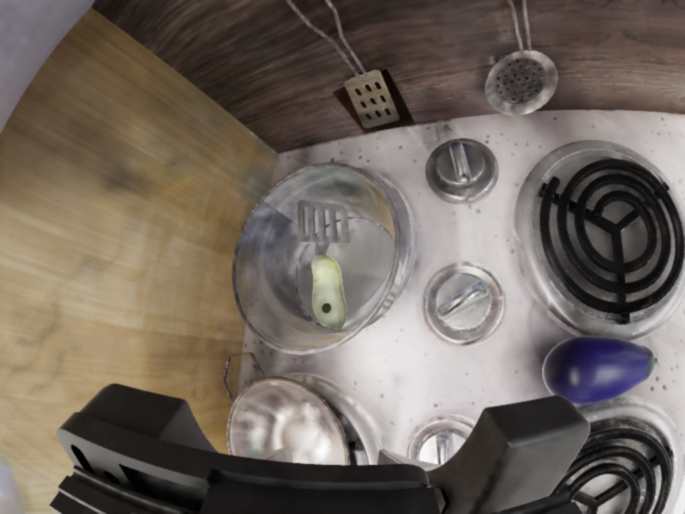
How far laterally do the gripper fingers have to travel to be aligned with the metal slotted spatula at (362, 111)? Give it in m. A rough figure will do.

right: 0.02 metres

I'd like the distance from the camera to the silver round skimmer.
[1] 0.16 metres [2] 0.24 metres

1

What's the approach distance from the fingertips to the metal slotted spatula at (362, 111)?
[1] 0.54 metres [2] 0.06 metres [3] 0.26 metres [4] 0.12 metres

4

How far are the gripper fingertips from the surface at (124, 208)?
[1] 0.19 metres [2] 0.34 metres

1

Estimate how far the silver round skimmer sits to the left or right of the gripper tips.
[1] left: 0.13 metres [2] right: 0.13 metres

2

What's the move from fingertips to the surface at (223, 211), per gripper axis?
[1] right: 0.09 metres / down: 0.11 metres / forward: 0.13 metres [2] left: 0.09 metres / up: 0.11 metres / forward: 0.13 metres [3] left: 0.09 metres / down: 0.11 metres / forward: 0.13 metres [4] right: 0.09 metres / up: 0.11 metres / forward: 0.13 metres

2

